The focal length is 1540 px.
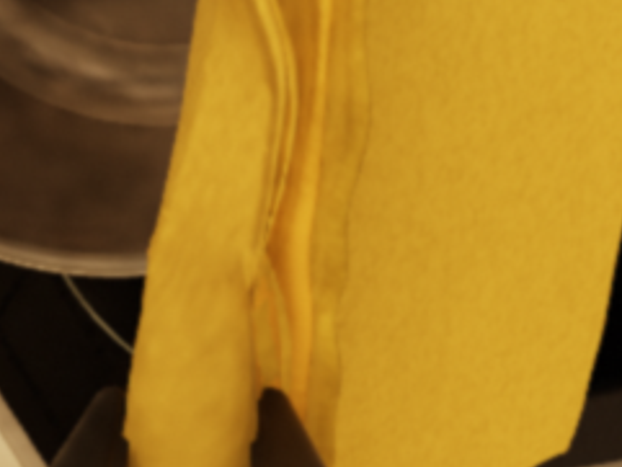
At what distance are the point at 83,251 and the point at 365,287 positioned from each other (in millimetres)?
100

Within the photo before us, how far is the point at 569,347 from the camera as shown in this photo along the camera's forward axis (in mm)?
210

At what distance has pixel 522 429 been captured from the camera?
0.686 ft

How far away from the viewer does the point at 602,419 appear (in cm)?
31.4

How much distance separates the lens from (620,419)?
0.313 m

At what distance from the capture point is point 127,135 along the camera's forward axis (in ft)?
0.935

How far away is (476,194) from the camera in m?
0.183

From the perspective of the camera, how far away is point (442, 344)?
0.189 metres

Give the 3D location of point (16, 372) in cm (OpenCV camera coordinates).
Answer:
(-6.6, 3.1, 34.1)

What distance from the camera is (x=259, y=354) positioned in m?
0.117

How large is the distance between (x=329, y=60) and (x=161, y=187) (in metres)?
0.159

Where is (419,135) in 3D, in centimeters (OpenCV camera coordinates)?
(1.2, -1.1, 17.1)

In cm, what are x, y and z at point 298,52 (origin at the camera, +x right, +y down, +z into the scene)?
(-0.1, -1.4, 11.8)

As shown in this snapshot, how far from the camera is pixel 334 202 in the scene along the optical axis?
0.381ft

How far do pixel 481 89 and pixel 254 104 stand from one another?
6.3cm

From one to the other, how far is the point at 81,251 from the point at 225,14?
0.484ft
